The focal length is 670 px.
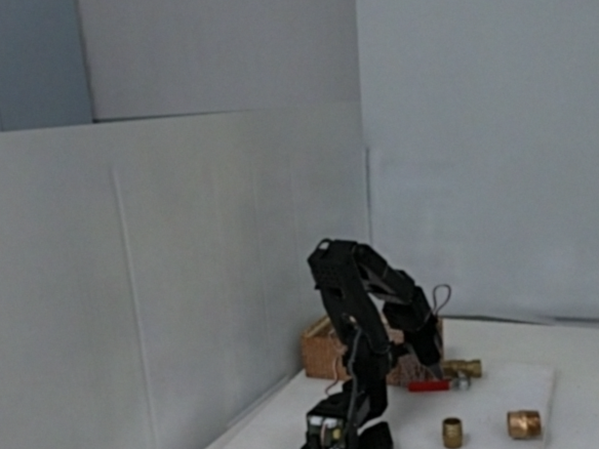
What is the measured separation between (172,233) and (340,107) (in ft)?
1.605

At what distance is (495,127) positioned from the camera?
1174 mm

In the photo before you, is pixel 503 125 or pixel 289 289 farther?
pixel 503 125

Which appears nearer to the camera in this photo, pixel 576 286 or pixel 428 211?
pixel 576 286

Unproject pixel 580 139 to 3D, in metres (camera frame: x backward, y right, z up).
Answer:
(-1.117, 0.483, 0.146)

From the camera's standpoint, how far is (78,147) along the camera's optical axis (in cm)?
69.6

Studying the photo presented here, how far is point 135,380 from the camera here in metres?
0.765

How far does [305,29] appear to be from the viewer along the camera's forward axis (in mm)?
2570

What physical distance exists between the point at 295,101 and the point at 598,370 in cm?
187.8

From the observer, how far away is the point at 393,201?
127.9cm

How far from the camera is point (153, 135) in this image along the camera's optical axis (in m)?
0.787

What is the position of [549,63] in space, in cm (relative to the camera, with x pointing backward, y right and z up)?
(-111.8, 42.6, 27.6)

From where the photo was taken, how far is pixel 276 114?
3.322 ft

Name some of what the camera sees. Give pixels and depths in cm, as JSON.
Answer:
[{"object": "brass ball valve", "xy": [462, 367], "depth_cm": 95.5}]

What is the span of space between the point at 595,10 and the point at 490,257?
0.457m

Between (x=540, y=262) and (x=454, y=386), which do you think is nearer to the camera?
(x=454, y=386)

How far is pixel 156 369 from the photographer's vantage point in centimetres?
79.4

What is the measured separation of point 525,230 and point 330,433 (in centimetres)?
63.4
